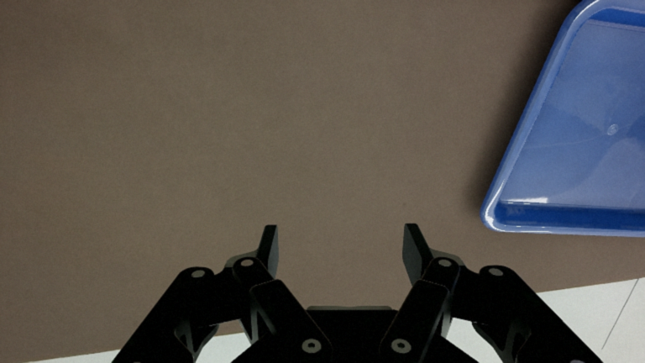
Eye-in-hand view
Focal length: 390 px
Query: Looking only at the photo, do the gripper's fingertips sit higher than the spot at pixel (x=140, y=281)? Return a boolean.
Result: True.
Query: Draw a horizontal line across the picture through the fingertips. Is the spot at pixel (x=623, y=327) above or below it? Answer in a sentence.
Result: In the picture, the spot at pixel (x=623, y=327) is below the fingertips.
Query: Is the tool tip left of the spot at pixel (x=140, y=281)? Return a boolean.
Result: false
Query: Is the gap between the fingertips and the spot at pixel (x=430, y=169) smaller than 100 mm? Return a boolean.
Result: false
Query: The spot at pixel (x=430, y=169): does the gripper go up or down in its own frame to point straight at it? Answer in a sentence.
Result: To aim directly at the spot at pixel (x=430, y=169), the end effector must shift, in its own frame, down.
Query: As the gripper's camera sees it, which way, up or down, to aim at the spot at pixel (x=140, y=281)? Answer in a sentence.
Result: As shown by the wrist cam, the gripper reaches the spot at pixel (x=140, y=281) in aim by moving down.
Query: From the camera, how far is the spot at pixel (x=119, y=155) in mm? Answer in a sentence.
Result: In camera coordinates, the spot at pixel (x=119, y=155) has a depth of 385 mm.
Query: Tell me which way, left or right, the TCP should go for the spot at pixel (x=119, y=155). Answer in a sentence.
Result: With the gripper as reference, the spot at pixel (x=119, y=155) sits to the left.
